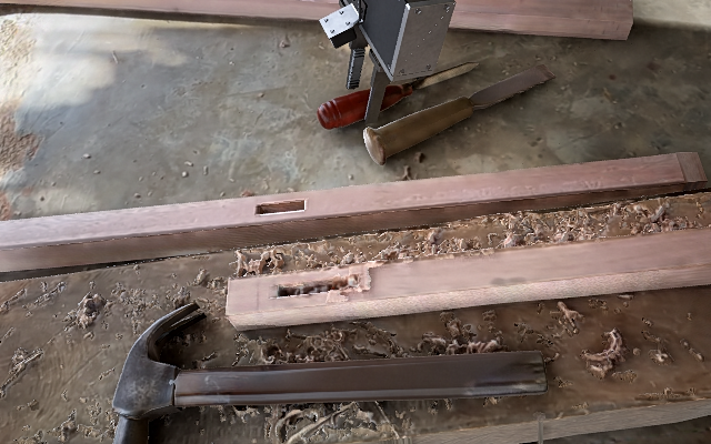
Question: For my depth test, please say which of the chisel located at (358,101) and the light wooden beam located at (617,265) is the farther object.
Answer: The chisel is farther.

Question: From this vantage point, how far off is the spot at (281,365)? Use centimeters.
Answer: 44.1 cm from the camera.

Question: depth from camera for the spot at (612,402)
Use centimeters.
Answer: Somewhere near 42.8 cm.

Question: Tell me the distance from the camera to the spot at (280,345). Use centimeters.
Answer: Looks like 46.9 cm.

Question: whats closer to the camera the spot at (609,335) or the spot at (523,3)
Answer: The spot at (609,335) is nearer.

